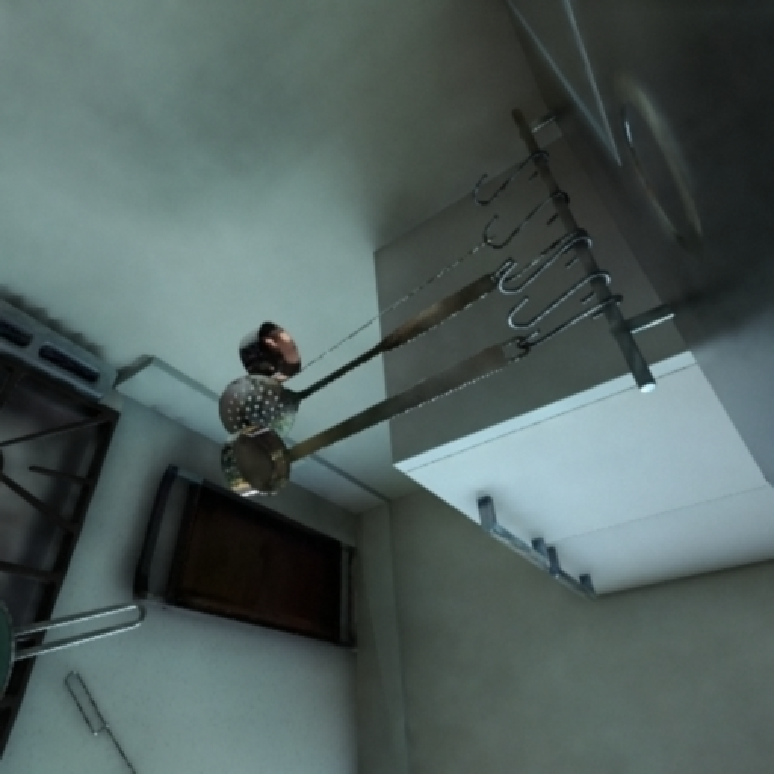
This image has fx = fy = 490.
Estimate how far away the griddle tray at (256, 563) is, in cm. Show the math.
True size ~ 22.5 cm
Opposite edges: (241, 627), (273, 509)
Apparent size = sqrt((273 - 241)**2 + (627 - 509)**2) = 122 px
Distance from the camera = focal length * true size / apparent size = 490 * 22.5 / 122 = 90.4 cm
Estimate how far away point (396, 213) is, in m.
0.615
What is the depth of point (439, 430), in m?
0.458
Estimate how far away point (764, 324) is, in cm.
13.0
